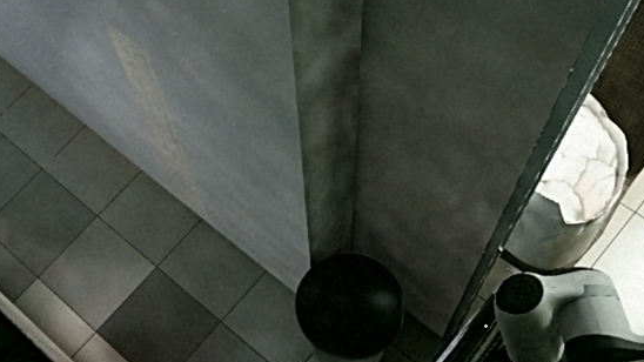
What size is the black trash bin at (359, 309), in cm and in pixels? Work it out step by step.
True span ≈ 29.7 cm
Opposite edges: (295, 306), (405, 306)
Span in pixels = 405 − 295 = 110 px
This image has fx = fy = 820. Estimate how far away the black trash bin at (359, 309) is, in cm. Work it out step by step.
Distance = focal length × true span ÷ span in pixels = 820 × 29.7 ÷ 110 = 221.4 cm
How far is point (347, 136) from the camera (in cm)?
182.5
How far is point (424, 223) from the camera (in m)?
1.981
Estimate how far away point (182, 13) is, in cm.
153.4
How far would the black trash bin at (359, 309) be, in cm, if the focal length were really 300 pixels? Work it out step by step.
Distance = focal length × true span ÷ span in pixels = 300 × 29.7 ÷ 110 = 81.0 cm
